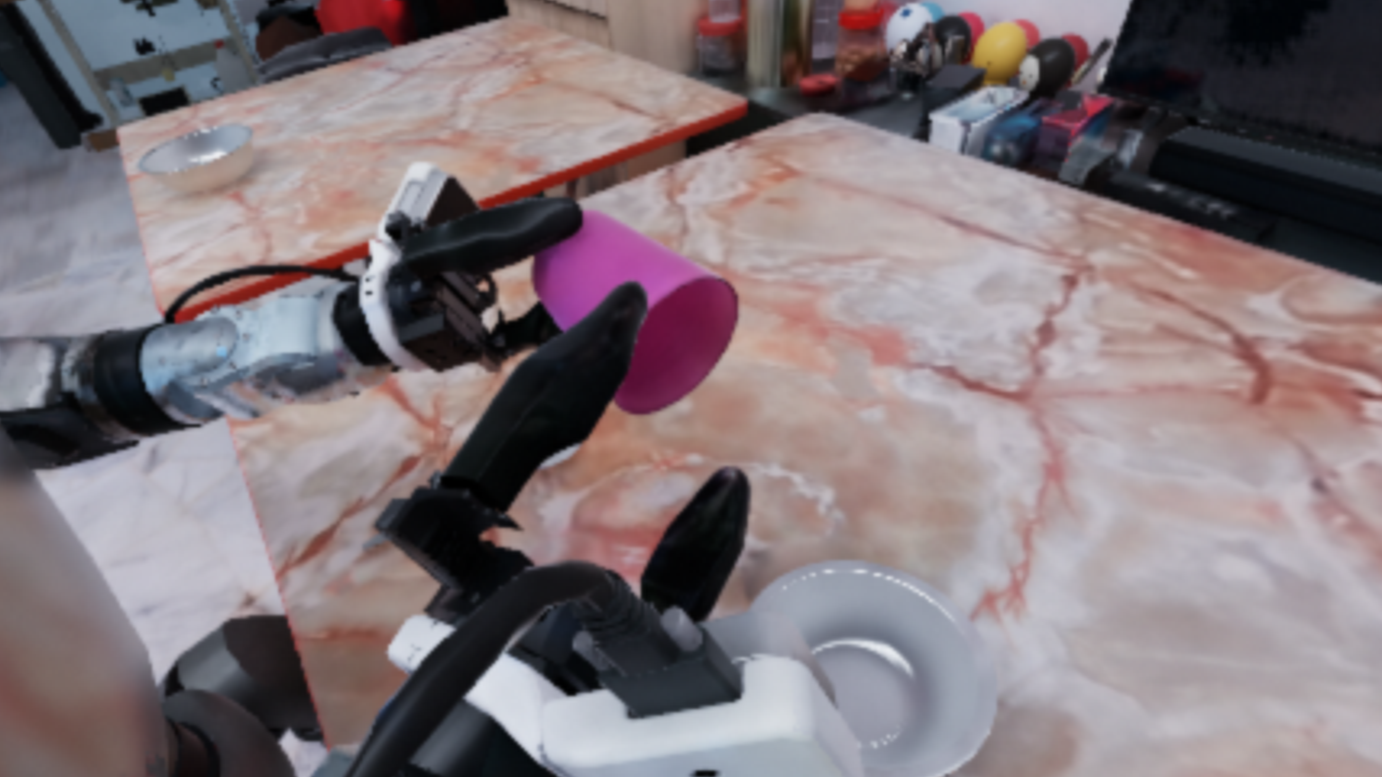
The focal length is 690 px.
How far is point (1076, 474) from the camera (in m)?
0.478
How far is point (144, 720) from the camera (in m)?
0.307
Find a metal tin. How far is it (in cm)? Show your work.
Position in the image: (791, 33)
Endpoints: (747, 30), (815, 30)
Size in pixels = 815 - 747 = 68 px
Physical size ≈ 14.3 cm
Distance = focal length * physical size / size in pixels = 690 * 14.3 / 68 = 145.1 cm
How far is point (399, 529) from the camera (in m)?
0.167
